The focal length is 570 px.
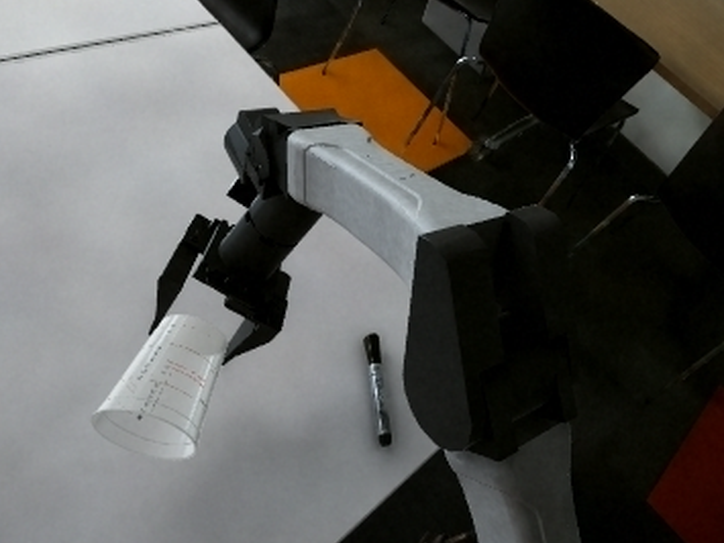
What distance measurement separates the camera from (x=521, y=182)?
216.2cm

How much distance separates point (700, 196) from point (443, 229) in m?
1.415

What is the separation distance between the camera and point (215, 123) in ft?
2.828

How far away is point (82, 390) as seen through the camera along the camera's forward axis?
0.601 metres

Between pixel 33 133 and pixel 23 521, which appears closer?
pixel 23 521

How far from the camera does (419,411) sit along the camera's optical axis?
13.21 inches

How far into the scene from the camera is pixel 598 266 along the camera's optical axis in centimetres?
202.0

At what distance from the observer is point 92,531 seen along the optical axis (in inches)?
21.05

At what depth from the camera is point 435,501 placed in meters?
1.373

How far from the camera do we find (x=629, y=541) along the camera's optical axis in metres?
0.607

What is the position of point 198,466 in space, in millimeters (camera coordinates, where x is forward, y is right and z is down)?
(589, -163, 197)

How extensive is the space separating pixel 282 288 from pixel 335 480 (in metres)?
0.215

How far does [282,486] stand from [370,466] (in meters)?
0.099

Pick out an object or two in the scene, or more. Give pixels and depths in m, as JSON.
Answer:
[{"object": "chair", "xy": [590, 54], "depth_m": 1.388}, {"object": "marker", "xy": [378, 374], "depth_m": 0.679}, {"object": "clear cup", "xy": [149, 386], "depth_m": 0.504}]

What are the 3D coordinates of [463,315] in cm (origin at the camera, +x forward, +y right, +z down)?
(28.4, 5.2, 2.2)

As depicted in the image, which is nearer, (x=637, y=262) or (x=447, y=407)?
(x=447, y=407)

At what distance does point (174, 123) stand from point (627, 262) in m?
1.790

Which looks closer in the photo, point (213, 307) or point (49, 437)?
point (49, 437)
